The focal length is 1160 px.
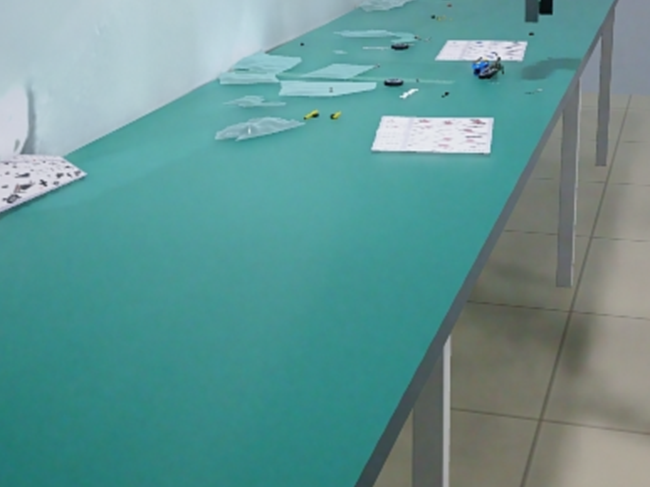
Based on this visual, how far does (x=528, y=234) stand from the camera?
354.9cm

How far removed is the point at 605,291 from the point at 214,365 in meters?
2.283

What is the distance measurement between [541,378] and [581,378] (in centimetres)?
8.9

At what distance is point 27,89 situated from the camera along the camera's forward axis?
5.027ft

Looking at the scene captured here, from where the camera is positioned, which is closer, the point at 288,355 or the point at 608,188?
the point at 288,355

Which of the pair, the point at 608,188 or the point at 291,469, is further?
the point at 608,188

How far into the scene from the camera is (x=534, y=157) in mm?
1633

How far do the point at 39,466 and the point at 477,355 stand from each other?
199.6 centimetres

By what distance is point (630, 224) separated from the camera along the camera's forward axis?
3.622 metres

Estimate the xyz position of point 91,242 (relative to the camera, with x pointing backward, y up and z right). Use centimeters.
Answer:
(-127.9, 0.1, -25.9)

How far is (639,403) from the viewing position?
2495 millimetres

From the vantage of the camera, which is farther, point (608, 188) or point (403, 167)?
point (608, 188)

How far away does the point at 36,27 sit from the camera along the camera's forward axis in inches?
60.55

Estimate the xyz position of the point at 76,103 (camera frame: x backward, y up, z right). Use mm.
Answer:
(-1660, 203, -360)

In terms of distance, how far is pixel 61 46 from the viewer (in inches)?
63.20

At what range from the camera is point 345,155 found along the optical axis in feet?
5.288

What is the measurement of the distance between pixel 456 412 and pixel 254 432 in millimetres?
1654

